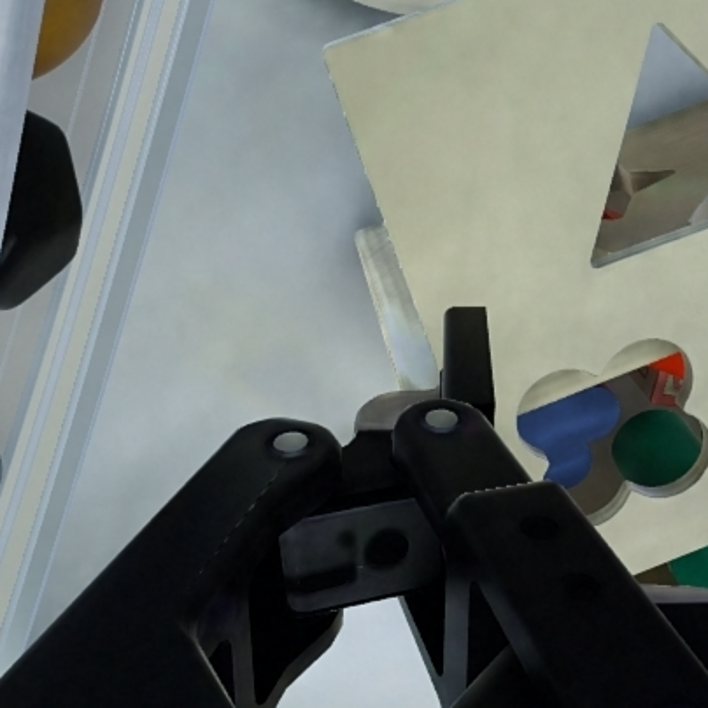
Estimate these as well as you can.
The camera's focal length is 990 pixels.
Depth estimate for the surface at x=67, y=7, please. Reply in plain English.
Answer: Around 26.7 cm.
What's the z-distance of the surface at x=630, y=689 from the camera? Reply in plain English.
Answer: It's roughly 7.7 cm from the lens.
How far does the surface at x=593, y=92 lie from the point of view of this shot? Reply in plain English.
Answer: 17.8 cm from the camera.
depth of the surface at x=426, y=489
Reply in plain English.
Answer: The surface at x=426, y=489 sits about 11.2 cm away.
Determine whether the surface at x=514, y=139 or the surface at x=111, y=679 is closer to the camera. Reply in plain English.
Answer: The surface at x=111, y=679 is nearer.
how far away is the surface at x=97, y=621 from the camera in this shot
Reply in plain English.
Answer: It's 9.3 cm away.
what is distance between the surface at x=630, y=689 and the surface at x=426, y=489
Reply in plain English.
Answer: It's about 3.9 cm.
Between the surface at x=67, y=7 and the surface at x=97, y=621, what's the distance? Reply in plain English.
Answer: 21.7 cm
